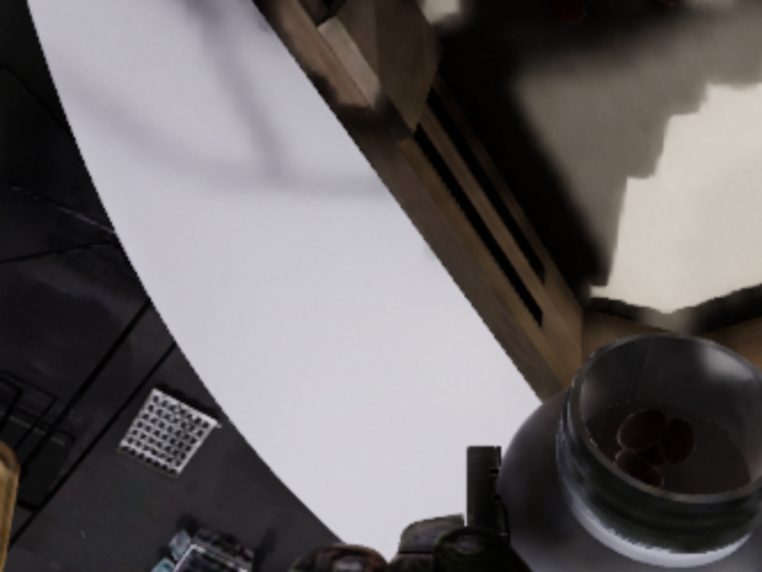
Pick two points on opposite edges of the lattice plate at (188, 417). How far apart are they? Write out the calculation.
Actual span ≈ 18.1 cm
Opposite edges: (135, 416), (194, 452)
Span in the image = √((194 − 135)² + (452 − 416)²) = 69 px
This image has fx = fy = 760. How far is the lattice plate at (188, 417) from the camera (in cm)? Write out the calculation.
Depth = focal length × actual span / span in the image = 760 × 18.1 / 69 = 199.4 cm
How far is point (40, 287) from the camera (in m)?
1.805
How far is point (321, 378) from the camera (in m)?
0.312
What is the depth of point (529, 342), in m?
0.212
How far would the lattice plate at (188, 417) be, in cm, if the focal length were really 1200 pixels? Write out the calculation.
Depth = focal length × actual span / span in the image = 1200 × 18.1 / 69 = 314.8 cm
